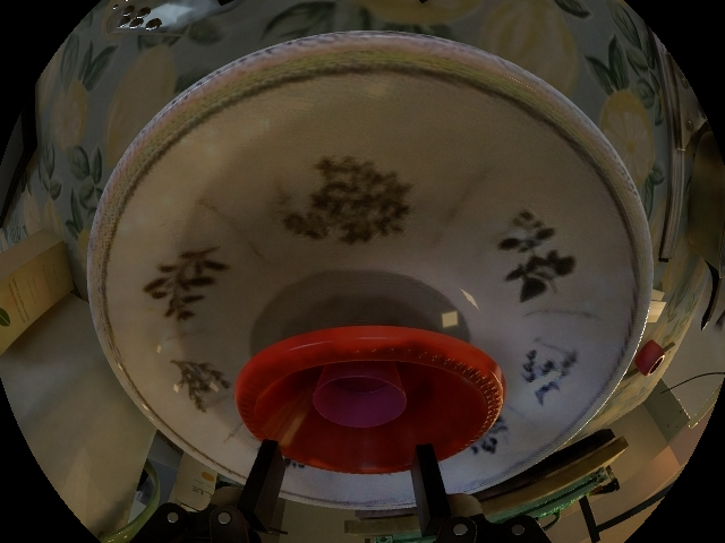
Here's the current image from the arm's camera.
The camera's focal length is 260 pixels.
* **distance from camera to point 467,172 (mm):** 88
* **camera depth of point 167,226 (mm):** 87
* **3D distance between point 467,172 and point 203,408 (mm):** 235
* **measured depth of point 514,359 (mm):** 157
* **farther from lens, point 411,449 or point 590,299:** point 411,449
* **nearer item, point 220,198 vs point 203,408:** point 220,198
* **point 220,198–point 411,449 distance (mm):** 193
